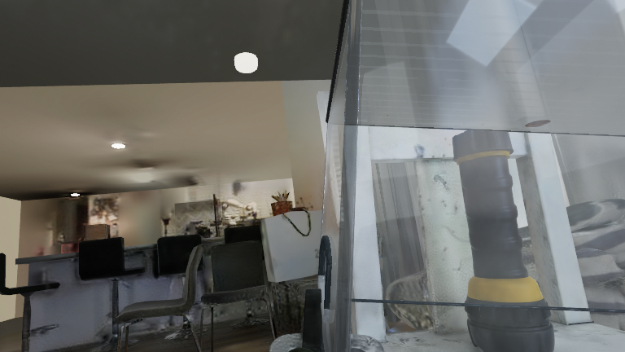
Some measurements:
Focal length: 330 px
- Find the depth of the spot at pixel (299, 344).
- 11.8 cm.
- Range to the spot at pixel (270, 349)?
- 11.5 cm.
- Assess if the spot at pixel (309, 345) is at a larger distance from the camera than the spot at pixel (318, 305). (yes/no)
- No.
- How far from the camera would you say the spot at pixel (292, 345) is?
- 11.7 cm.
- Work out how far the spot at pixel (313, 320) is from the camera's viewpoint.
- 12.7 cm.
